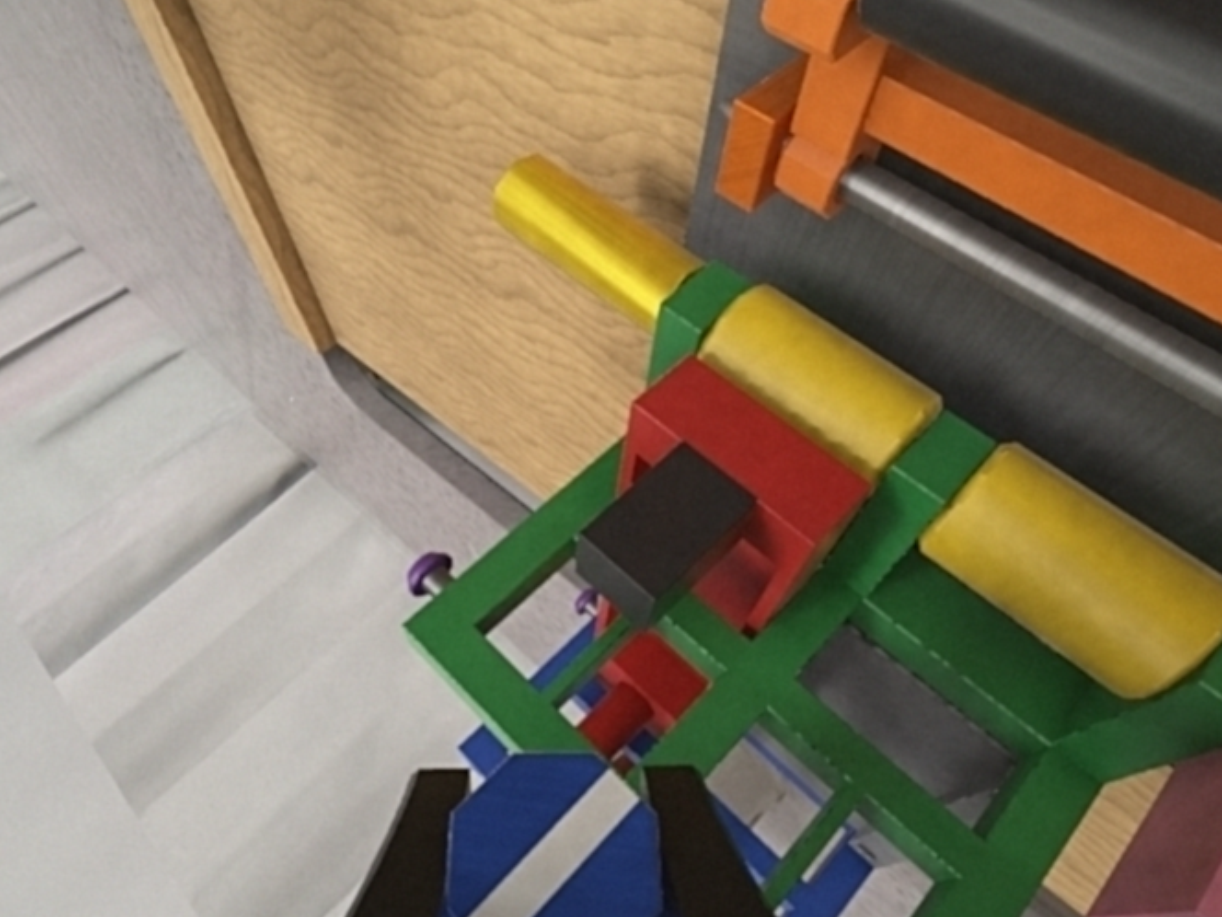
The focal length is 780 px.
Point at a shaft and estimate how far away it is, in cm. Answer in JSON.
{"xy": [621, 249], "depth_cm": 14.9}
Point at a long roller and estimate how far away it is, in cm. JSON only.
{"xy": [1027, 26], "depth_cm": 7.2}
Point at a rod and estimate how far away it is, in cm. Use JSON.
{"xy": [954, 240], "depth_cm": 11.1}
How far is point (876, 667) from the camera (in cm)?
16.1
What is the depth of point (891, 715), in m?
0.17
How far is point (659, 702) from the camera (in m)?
0.23
